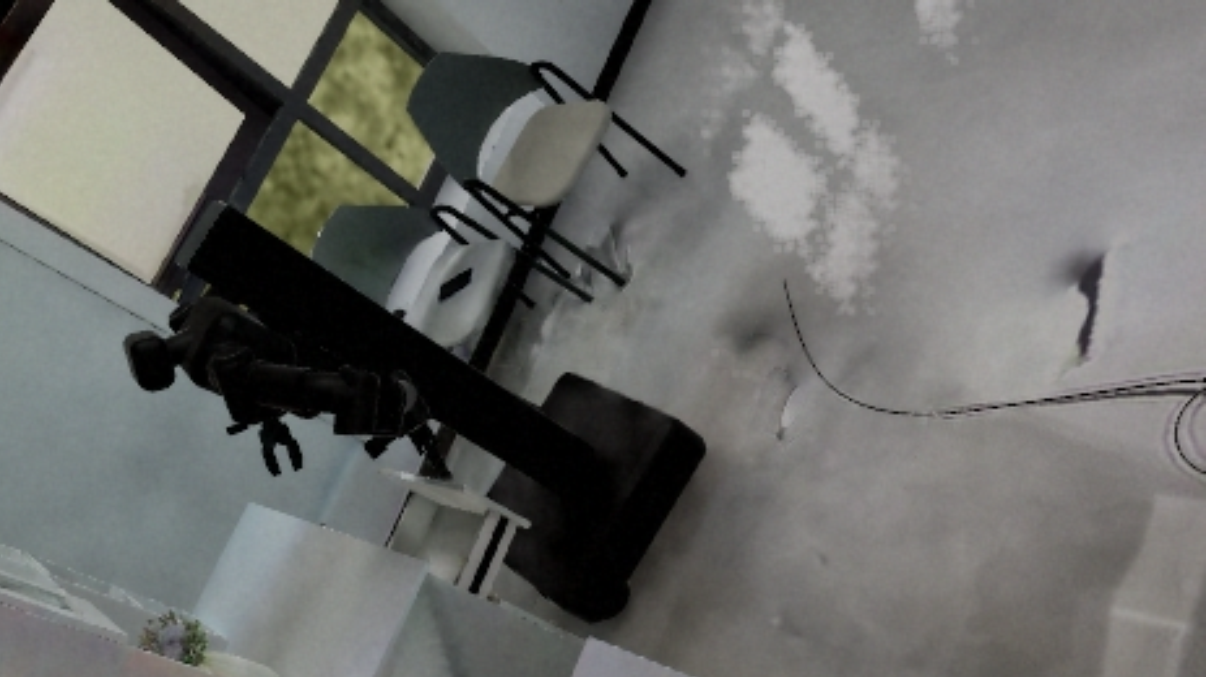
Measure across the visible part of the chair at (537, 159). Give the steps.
Physical size ≈ 53.8 cm
Opposite edges: (492, 216), (591, 93)
Size in the image = √((591 − 492)² + (216 − 93)²) = 158 px
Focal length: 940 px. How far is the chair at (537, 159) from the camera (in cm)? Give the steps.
Depth = focal length × physical size / size in the image = 940 × 53.8 / 158 = 320.1 cm
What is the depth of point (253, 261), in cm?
201.2
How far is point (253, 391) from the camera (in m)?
1.83
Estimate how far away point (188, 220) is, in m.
3.42
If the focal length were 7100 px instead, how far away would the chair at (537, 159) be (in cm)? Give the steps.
Depth = focal length × physical size / size in the image = 7100 × 53.8 / 158 = 2417.6 cm
